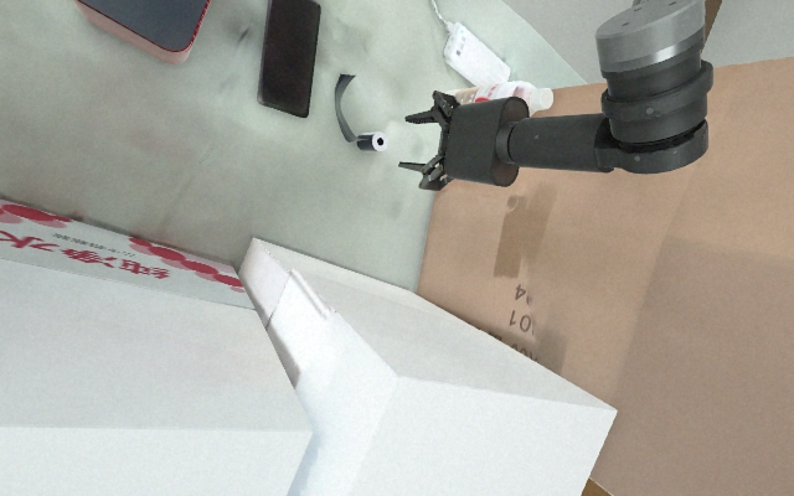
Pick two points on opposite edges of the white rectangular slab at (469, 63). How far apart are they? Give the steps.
True size ~ 7.6 cm
Edge pixels: (460, 74), (486, 46)
Apparent size = sqrt((486 - 460)**2 + (74 - 46)**2) = 38 px
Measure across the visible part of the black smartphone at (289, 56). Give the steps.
True size ~ 7.7 cm
Edge pixels: (262, 53), (315, 59)
Apparent size = sqrt((315 - 262)**2 + (59 - 53)**2) = 53 px
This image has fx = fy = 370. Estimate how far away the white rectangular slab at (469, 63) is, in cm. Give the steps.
Distance from the camera = focal length * true size / apparent size = 370 * 7.6 / 38 = 74.0 cm
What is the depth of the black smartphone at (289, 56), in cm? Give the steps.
Distance from the camera = focal length * true size / apparent size = 370 * 7.7 / 53 = 53.8 cm
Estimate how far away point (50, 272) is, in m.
0.33
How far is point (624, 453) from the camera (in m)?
0.44
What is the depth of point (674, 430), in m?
0.40
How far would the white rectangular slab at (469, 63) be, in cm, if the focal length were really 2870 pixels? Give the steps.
Distance from the camera = focal length * true size / apparent size = 2870 * 7.6 / 38 = 574.0 cm
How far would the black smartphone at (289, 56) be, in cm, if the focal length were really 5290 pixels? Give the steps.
Distance from the camera = focal length * true size / apparent size = 5290 * 7.7 / 53 = 768.5 cm
